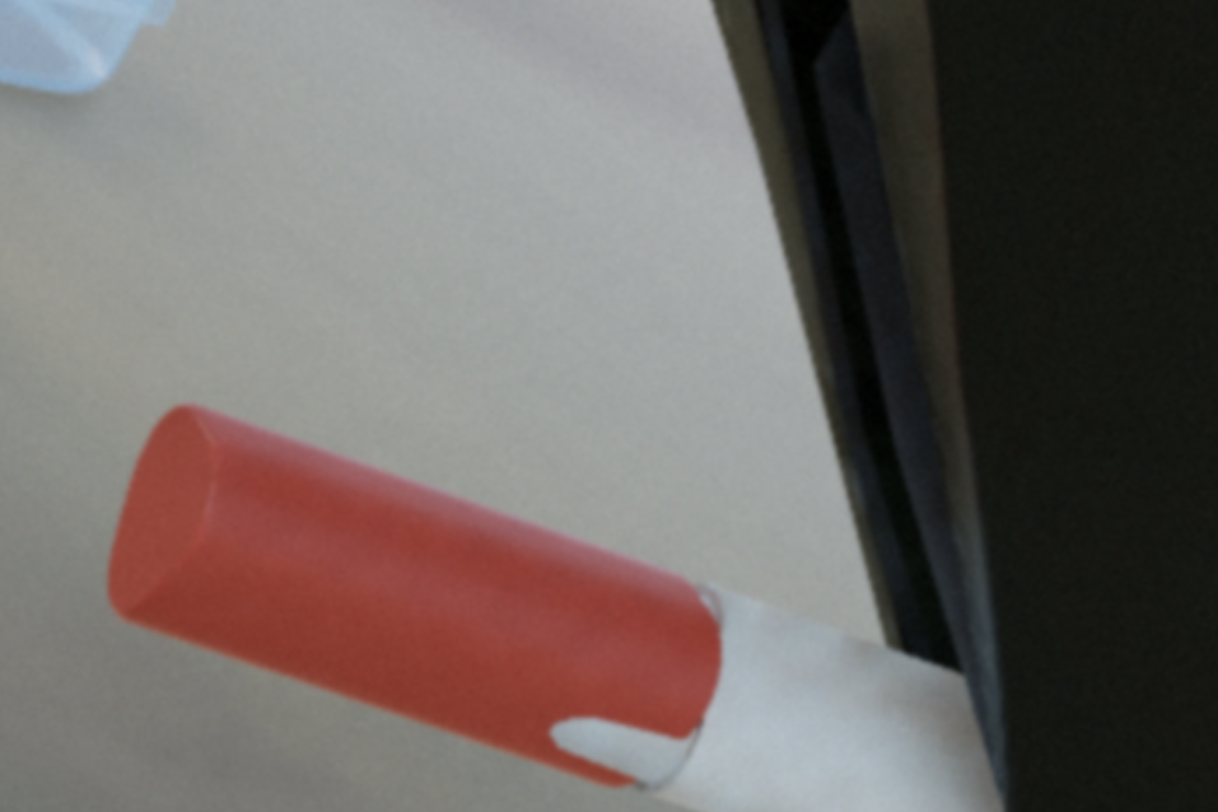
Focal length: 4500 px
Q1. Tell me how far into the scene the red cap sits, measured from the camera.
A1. 246 millimetres

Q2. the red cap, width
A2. 13 millimetres

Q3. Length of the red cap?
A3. 34 millimetres

